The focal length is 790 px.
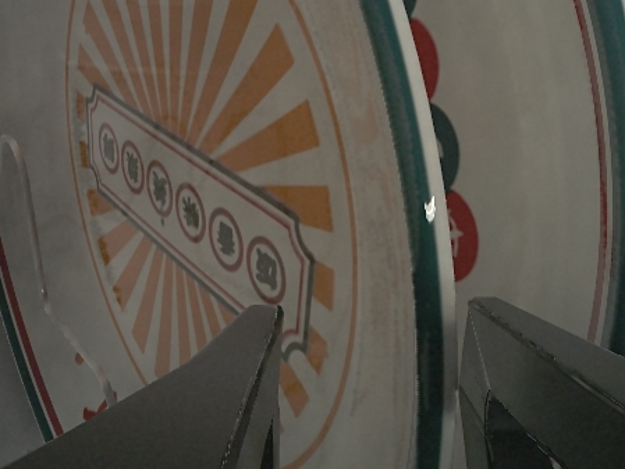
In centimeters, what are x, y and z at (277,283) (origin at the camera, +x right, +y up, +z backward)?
(-0.6, -0.9, -14.4)

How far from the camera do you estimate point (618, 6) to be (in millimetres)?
93

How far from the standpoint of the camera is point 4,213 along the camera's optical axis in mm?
238

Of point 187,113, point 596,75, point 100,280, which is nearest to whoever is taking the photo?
point 596,75

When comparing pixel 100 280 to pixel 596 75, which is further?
pixel 100 280

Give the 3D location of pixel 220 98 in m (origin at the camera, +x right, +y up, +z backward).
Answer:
(-0.017, 0.025, -0.146)

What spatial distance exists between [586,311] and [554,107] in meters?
0.03

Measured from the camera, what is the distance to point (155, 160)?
0.572ft

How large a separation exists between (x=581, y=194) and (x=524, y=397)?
0.04 m

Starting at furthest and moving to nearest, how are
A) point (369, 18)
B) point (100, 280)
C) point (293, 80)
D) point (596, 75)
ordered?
1. point (100, 280)
2. point (293, 80)
3. point (596, 75)
4. point (369, 18)

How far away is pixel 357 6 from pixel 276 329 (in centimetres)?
3.8

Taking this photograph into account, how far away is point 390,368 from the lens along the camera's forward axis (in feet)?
0.36

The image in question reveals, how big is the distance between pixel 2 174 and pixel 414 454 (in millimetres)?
185

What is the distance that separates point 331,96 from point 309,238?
2.6 cm

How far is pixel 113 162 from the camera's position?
19.5 centimetres

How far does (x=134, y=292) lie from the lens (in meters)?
0.20

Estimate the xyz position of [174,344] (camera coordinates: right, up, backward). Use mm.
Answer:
(-33, -26, -188)

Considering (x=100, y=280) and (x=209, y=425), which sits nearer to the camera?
(x=209, y=425)

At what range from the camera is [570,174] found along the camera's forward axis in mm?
116

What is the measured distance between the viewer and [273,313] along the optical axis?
98mm

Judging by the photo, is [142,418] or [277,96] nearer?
[142,418]

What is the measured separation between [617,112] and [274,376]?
5.1cm

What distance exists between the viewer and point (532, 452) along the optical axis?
95 millimetres
